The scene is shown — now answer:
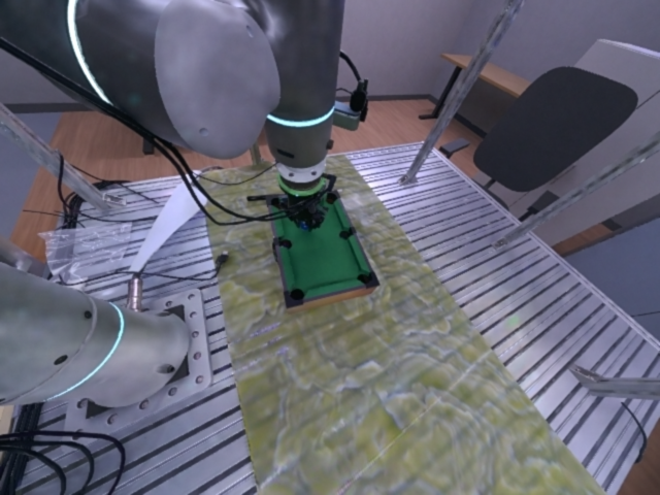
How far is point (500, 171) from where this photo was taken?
1.279 metres

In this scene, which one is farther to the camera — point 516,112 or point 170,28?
point 516,112

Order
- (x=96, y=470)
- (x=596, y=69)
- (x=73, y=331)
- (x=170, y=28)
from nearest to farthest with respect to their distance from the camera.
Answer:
(x=170, y=28)
(x=73, y=331)
(x=96, y=470)
(x=596, y=69)

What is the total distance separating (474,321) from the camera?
54.5 cm

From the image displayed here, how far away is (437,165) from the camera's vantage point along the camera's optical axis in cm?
96.5

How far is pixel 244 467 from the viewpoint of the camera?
1.105 feet

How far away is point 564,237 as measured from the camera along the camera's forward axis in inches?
53.22

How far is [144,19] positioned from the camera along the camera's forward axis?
0.360 ft

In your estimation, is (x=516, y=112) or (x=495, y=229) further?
(x=516, y=112)

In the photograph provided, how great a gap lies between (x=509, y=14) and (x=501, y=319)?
0.762 m

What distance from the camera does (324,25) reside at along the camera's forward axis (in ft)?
0.535

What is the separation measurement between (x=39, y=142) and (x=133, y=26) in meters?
0.620

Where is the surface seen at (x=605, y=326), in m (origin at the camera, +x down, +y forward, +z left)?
(0.251, 0.610, -0.876)

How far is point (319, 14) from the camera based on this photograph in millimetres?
156

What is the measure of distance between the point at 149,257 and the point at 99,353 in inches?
10.52

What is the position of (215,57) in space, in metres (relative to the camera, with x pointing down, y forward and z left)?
(-0.122, 0.123, 0.073)

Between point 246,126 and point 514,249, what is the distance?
0.951m
